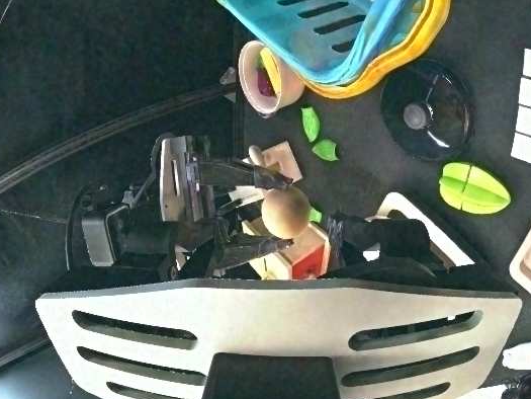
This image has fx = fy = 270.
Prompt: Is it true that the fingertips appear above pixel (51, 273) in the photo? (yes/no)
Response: yes

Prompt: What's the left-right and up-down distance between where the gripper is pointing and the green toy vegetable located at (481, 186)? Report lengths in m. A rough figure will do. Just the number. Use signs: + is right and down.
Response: +0.19, -0.02

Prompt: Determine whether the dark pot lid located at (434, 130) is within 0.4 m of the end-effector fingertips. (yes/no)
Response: yes

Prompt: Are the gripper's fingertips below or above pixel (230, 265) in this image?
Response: above

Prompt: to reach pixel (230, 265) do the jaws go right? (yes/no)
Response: no

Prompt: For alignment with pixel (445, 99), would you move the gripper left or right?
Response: right

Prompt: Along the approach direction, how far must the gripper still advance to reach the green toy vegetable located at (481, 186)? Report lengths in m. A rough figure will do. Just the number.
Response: 0.04

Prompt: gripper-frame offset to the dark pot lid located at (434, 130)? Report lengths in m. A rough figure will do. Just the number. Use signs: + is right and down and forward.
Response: +0.16, -0.07, +0.09

